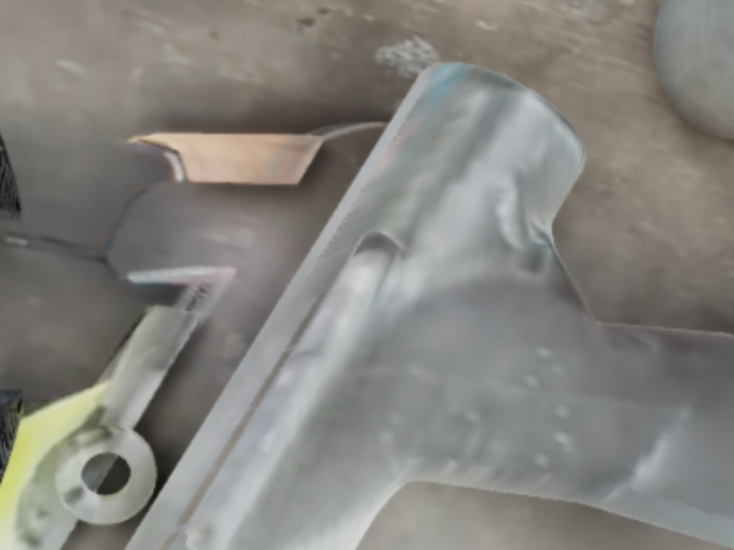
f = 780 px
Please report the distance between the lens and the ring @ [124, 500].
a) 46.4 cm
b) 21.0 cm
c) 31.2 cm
b
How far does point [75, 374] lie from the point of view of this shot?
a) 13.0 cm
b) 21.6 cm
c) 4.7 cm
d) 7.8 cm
b
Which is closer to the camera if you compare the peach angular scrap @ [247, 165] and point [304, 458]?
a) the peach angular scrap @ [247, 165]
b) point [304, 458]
b
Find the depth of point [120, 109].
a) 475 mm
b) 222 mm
b
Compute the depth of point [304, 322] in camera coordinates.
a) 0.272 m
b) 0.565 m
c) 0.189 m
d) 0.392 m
c
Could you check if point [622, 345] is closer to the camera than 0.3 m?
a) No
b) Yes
b
